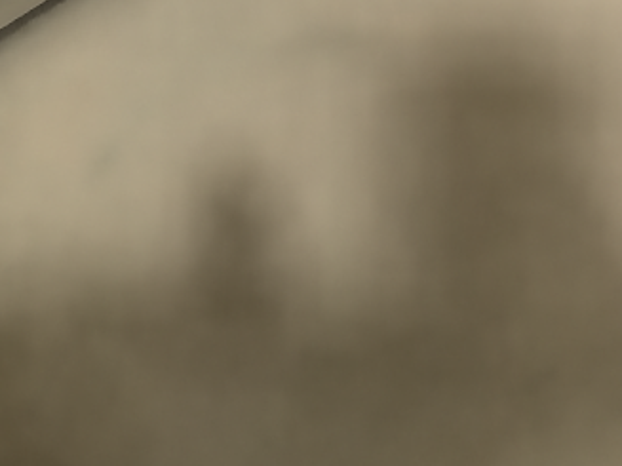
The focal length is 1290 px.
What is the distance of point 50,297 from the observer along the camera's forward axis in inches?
6.99

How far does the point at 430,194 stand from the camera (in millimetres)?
173

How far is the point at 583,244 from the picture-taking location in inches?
6.80

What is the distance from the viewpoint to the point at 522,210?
0.173 m

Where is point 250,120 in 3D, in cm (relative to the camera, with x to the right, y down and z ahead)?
(-0.8, -1.5, 17.4)

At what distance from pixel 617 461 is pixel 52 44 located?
0.311 ft

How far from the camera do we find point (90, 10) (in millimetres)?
175

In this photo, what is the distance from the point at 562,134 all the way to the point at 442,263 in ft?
0.076

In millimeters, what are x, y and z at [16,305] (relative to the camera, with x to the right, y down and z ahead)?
(-41, 10, 178)

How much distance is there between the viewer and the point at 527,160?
0.172 m

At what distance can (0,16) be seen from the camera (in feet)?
0.542

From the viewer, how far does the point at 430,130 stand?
0.567 ft

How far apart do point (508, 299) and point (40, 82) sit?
7.0cm

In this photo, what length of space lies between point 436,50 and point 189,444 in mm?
63

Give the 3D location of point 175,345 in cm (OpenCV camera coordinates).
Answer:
(-1.9, 1.5, 17.7)

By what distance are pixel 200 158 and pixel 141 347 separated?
0.027m

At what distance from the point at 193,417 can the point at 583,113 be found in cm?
6.7

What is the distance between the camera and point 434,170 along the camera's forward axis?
17.3 centimetres
